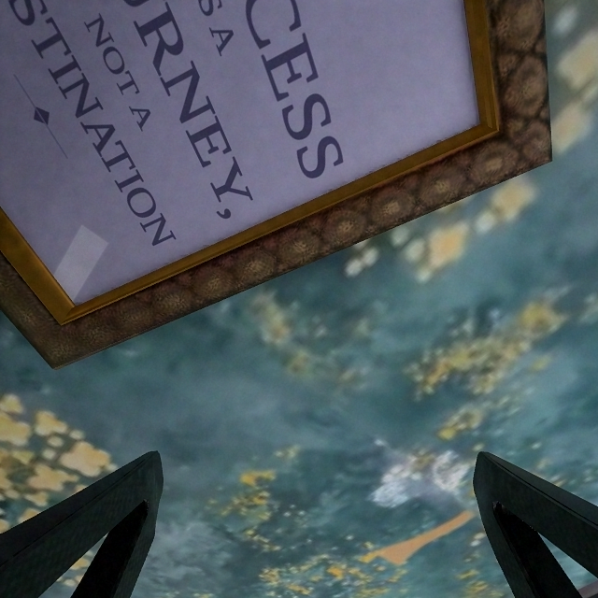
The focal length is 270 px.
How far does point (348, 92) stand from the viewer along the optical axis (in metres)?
0.098

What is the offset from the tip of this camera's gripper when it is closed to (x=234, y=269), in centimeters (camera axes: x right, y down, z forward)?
(-3.3, -6.5, 3.2)

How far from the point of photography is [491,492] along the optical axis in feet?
0.239

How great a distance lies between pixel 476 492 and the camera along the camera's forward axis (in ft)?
0.267

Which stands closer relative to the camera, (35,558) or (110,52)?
(35,558)

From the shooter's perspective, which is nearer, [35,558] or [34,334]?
[35,558]

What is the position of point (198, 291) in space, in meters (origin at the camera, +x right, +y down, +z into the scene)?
(-0.044, -0.003, 0.116)

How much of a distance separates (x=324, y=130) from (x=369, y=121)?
1.7cm

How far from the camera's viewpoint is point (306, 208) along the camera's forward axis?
0.109m

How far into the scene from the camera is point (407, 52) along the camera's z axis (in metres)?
0.094

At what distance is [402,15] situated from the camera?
3.57 inches

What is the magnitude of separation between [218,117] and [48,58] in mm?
59

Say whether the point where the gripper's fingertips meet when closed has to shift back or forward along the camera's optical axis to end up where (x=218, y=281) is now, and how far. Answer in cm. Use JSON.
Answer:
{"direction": "forward", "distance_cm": 3.4}

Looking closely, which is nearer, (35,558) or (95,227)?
(35,558)

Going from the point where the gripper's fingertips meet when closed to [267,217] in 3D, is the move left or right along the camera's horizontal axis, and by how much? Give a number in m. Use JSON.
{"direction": "left", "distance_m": 0.018}

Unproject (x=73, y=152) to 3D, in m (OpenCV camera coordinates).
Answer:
(-0.087, -0.056, 0.102)

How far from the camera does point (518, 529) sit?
0.069 m

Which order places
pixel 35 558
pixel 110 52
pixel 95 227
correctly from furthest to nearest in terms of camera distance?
pixel 95 227, pixel 110 52, pixel 35 558

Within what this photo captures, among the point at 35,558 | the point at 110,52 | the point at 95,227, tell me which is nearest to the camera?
the point at 35,558

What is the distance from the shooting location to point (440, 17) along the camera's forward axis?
9.1 cm

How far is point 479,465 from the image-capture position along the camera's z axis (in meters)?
0.080

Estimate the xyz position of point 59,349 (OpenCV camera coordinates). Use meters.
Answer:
(-0.112, 0.024, 0.124)

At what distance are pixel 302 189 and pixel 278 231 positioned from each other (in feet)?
0.064

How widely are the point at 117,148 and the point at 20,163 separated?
39 millimetres

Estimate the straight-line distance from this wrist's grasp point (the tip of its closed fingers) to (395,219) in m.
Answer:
0.095

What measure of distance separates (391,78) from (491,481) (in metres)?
0.134

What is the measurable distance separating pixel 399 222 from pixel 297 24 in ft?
0.253
